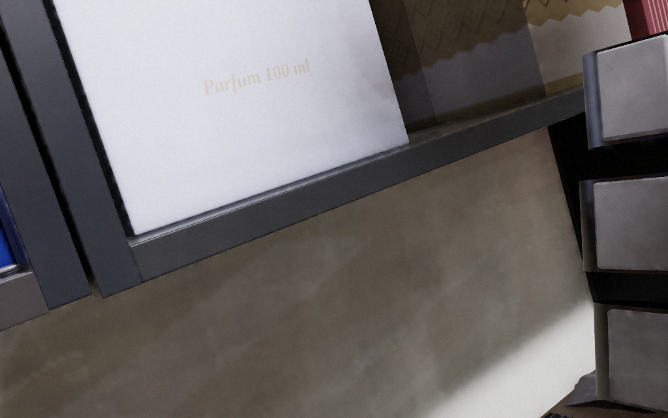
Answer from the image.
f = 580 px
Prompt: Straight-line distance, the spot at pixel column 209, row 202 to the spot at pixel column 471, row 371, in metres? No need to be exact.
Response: About 0.46 metres.

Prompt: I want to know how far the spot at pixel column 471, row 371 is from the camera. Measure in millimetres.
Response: I'd say 595 millimetres.

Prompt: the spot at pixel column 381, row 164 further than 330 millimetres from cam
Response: Nope

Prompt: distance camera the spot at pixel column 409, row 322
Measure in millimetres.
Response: 555 millimetres or so.

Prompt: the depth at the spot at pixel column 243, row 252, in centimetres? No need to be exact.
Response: The depth is 47 centimetres.

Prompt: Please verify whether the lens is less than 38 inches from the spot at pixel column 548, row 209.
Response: Yep

